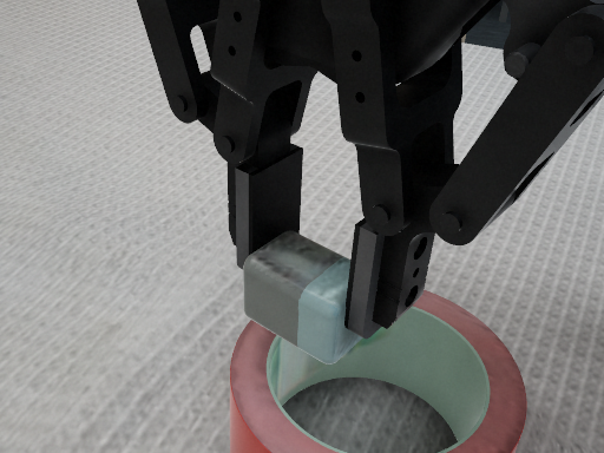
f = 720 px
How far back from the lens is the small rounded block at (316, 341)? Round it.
around 20 cm

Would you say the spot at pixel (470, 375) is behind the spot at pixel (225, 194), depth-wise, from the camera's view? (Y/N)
N

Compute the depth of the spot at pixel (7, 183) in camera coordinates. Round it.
around 43 cm

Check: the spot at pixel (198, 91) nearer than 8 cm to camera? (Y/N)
N

